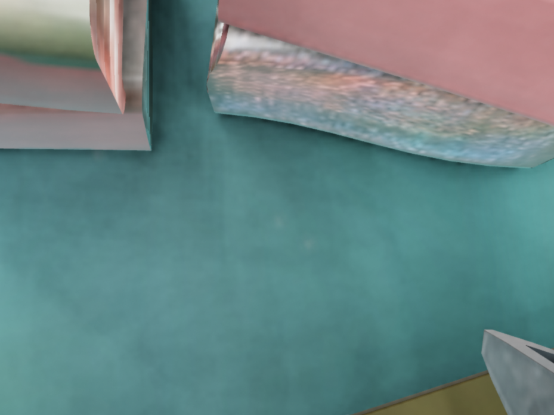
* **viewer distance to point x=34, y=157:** 25.8 cm
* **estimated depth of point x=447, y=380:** 26.1 cm
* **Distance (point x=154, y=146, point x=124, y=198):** 2.4 cm
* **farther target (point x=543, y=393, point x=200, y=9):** Point x=200, y=9
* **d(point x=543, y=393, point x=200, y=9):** 22.4 cm
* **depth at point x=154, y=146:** 26.3 cm
